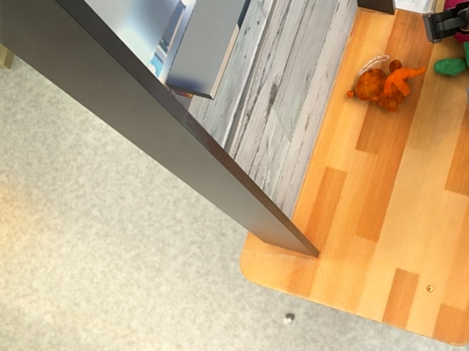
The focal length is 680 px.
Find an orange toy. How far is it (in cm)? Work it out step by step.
Pixel: (397, 83)
Edges: (360, 70), (409, 91)
Size in pixels = √((409 − 360)² + (91 − 70)²) = 53 px
Real size ≈ 7.0 cm
Distance from the camera = focal length × real size ÷ size in pixels = 680 × 7.0 ÷ 53 = 89.8 cm
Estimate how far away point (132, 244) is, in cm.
148.0
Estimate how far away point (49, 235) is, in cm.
151.5
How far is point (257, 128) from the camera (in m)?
0.623
